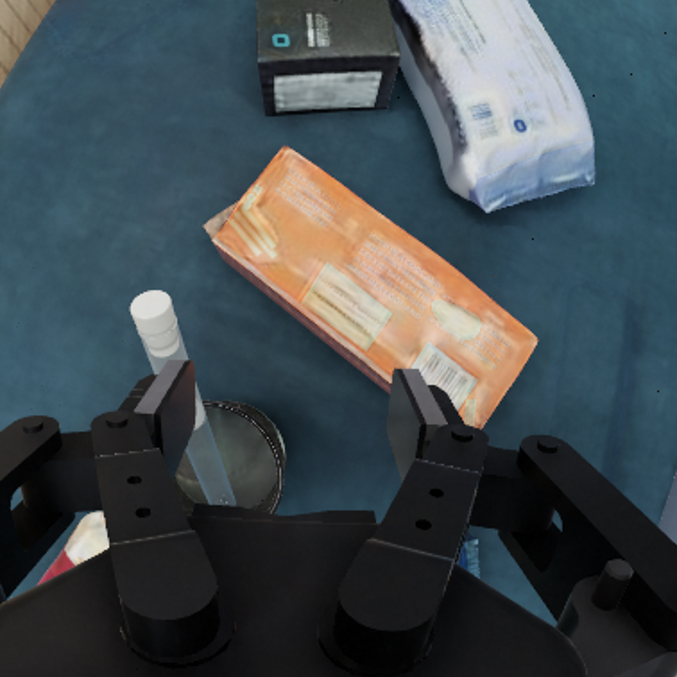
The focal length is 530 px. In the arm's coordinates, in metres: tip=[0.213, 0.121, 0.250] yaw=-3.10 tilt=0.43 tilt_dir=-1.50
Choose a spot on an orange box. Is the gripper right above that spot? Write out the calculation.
Orange box: at (316, 246)
Going straight down, the gripper lands at: (299, 393)
Error right in the picture ≈ 0.008 m
Error up in the picture ≈ 0.096 m
Picture right, in the arm's axes = (cos(yaw), sin(yaw)) = (cos(-3.10), sin(-3.10)) = (-0.999, -0.042)
Picture up, in the arm's axes = (-sin(yaw), cos(yaw)) = (0.042, -0.999)
Move = error right · picture right + error up · picture up = 0.008 · (-0.999, -0.042) + 0.096 · (0.042, -0.999) = (-0.004, -0.096) m
Target = tip + move = (0.213, 0.121) + (-0.004, -0.096) = (0.209, 0.025) m
Distance to move = √((-0.004)² + (-0.096)²) = 0.096 m
Lined up (within 0.02 m)? 0.096 ≥ 0.02, so no
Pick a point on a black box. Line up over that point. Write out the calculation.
Black box: at (316, 13)
Going straight down, the gripper lands at: (299, 393)
Error right in the picture ≈ 0.005 m
Error up in the picture ≈ 0.267 m
Picture right, in the arm's axes = (cos(yaw), sin(yaw)) = (cos(-3.10), sin(-3.10)) = (-0.999, -0.042)
Picture up, in the arm's axes = (-sin(yaw), cos(yaw)) = (0.042, -0.999)
Move = error right · picture right + error up · picture up = 0.005 · (-0.999, -0.042) + 0.267 · (0.042, -0.999) = (0.006, -0.267) m
Target = tip + move = (0.213, 0.121) + (0.006, -0.267) = (0.219, -0.146) m
Distance to move = √(0.006² + (-0.267)²) = 0.267 m
Already lined up (within 0.02 m)? 0.267 ≥ 0.02, so no
